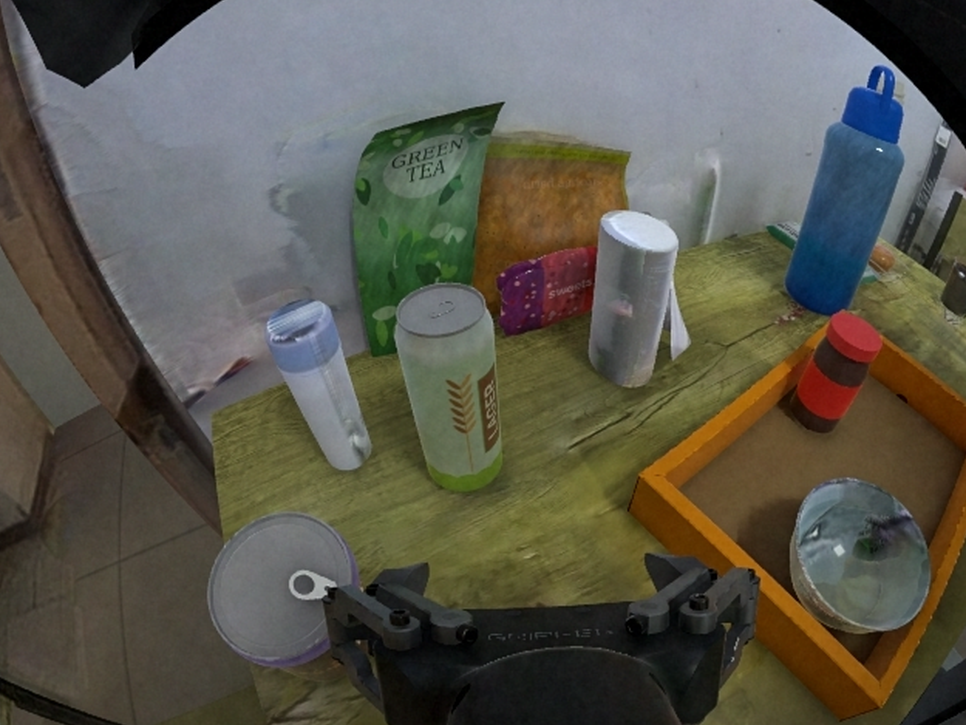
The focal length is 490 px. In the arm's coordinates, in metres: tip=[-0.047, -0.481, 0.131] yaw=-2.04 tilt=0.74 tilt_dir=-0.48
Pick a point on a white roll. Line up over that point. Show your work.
White roll: pixel (626, 249)
Where the gripper would land: (533, 627)
Offset right in the image ≈ 0.086 m
Offset up in the image ≈ 0.239 m
Image right, in the arm's axes = (cos(yaw), sin(yaw)) = (cos(-2.04), sin(-2.04)) = (-0.452, -0.892)
Image up, in the arm's axes = (-sin(yaw), cos(yaw)) = (0.892, -0.452)
Move = offset right · image right + offset up · image up = 0.086 · (-0.452, -0.892) + 0.239 · (0.892, -0.452) = (0.174, -0.185) m
Target = tip + move = (-0.047, -0.481) + (0.174, -0.185) = (0.127, -0.666) m
Length of the move = √(0.174² + (-0.185)²) = 0.254 m
Lined up before the move (within 0.02 m)? 0.254 ≥ 0.02, so no
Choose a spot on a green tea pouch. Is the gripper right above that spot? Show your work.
Green tea pouch: pixel (404, 183)
Where the gripper would land: (533, 627)
Offset right in the image ≈ -0.098 m
Offset up in the image ≈ 0.311 m
Image right, in the arm's axes = (cos(yaw), sin(yaw)) = (cos(-2.04), sin(-2.04)) = (-0.452, -0.892)
Image up, in the arm's axes = (-sin(yaw), cos(yaw)) = (0.892, -0.452)
Move = offset right · image right + offset up · image up = -0.098 · (-0.452, -0.892) + 0.311 · (0.892, -0.452) = (0.322, -0.053) m
Target = tip + move = (-0.047, -0.481) + (0.322, -0.053) = (0.275, -0.534) m
Length of the move = √(0.322² + (-0.053)²) = 0.326 m
Lined up (within 0.02 m)? 0.326 ≥ 0.02, so no
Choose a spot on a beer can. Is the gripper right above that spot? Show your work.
Beer can: pixel (428, 343)
Where the gripper would land: (533, 627)
Offset right in the image ≈ -0.057 m
Offset up in the image ≈ 0.116 m
Image right, in the arm's axes = (cos(yaw), sin(yaw)) = (cos(-2.04), sin(-2.04)) = (-0.452, -0.892)
Image up, in the arm's axes = (-sin(yaw), cos(yaw)) = (0.892, -0.452)
Move = offset right · image right + offset up · image up = -0.057 · (-0.452, -0.892) + 0.116 · (0.892, -0.452) = (0.129, -0.002) m
Target = tip + move = (-0.047, -0.481) + (0.129, -0.002) = (0.082, -0.483) m
Length of the move = √(0.129² + (-0.002)²) = 0.129 m
Lined up (within 0.02 m)? 0.129 ≥ 0.02, so no
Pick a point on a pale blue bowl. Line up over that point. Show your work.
Pale blue bowl: pixel (849, 574)
Where the gripper would land: (533, 627)
Offset right in the image ≈ 0.255 m
Offset up in the image ≈ 0.004 m
Image right, in the arm's axes = (cos(yaw), sin(yaw)) = (cos(-2.04), sin(-2.04)) = (-0.452, -0.892)
Image up, in the arm's axes = (-sin(yaw), cos(yaw)) = (0.892, -0.452)
Move = offset right · image right + offset up · image up = 0.255 · (-0.452, -0.892) + 0.004 · (0.892, -0.452) = (-0.112, -0.229) m
Target = tip + move = (-0.047, -0.481) + (-0.112, -0.229) = (-0.159, -0.710) m
Length of the move = √((-0.112)² + (-0.229)²) = 0.255 m
Lined up before the move (within 0.02 m)? 0.255 ≥ 0.02, so no
